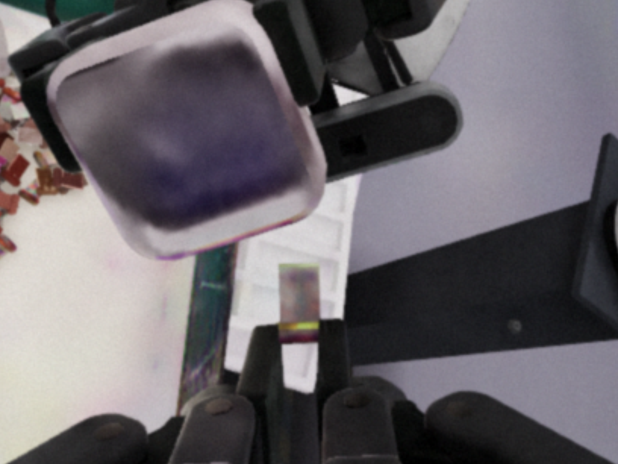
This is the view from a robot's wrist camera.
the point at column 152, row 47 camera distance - 124 mm
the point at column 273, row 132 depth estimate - 130 mm
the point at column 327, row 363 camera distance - 139 mm
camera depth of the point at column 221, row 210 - 139 mm
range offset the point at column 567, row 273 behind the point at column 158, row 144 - 651 mm
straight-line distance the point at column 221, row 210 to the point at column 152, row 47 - 36 mm
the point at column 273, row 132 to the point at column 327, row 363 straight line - 50 mm
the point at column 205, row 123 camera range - 130 mm
